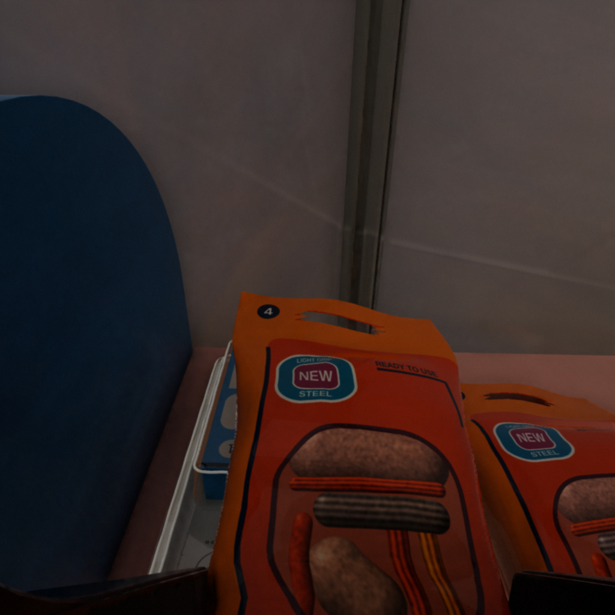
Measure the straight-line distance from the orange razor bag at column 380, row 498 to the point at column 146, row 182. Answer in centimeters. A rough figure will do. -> 14 centimeters
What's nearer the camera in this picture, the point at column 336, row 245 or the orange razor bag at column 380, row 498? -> The orange razor bag at column 380, row 498
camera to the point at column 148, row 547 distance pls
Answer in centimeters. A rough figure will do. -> 16 centimeters
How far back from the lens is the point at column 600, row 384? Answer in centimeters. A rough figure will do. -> 23 centimeters
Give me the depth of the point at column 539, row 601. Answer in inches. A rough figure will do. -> 4 inches
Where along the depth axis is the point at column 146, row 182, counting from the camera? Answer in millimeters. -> 180 millimeters
